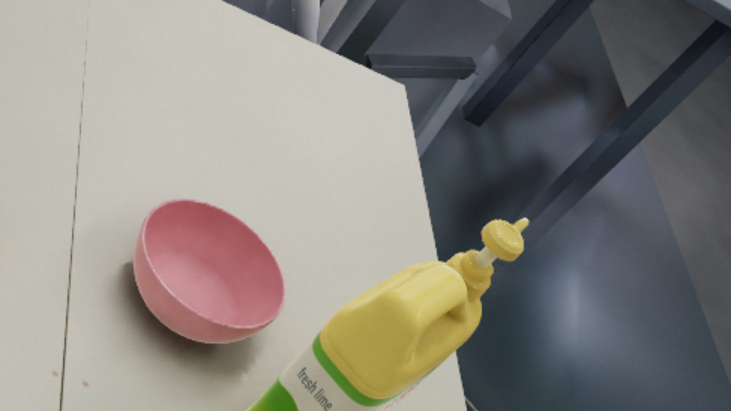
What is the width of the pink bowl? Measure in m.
0.13m
